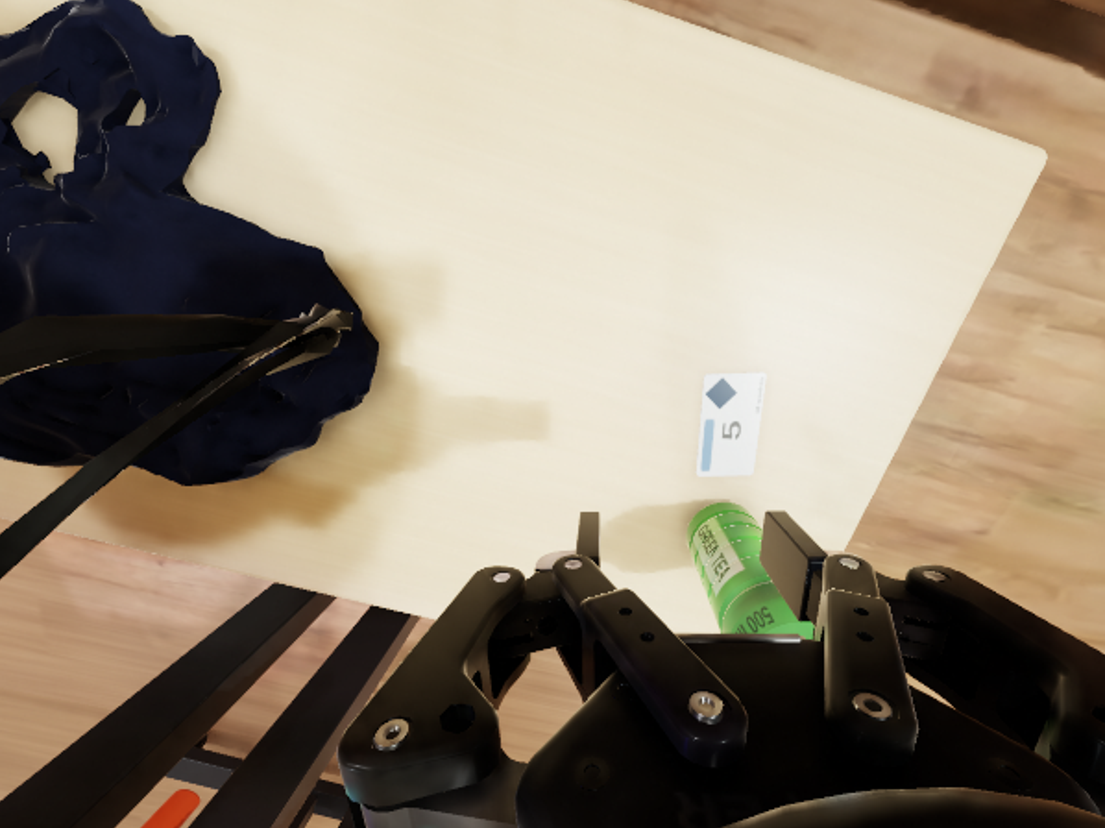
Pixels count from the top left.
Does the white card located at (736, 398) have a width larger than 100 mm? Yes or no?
No.
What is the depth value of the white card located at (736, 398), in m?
0.359 m.
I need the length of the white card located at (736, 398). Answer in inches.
3.3 in.
